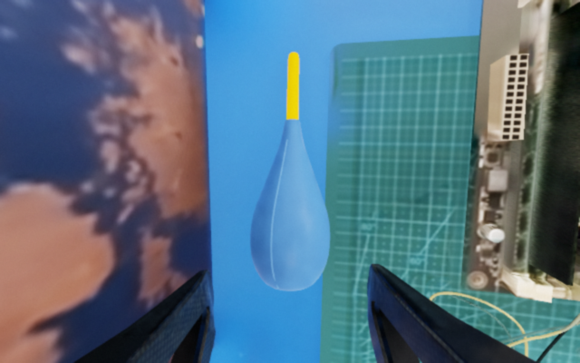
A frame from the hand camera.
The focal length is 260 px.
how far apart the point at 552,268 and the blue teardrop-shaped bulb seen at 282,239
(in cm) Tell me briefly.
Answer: Approximately 12.7 cm.
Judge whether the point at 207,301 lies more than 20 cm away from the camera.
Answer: No.
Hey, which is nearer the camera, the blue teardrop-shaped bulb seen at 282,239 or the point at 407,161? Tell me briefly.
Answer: Going with the blue teardrop-shaped bulb seen at 282,239.
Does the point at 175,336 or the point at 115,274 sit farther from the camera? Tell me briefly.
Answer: The point at 115,274 is the farther one.
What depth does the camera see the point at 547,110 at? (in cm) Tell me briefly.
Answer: Depth: 12.5 cm.
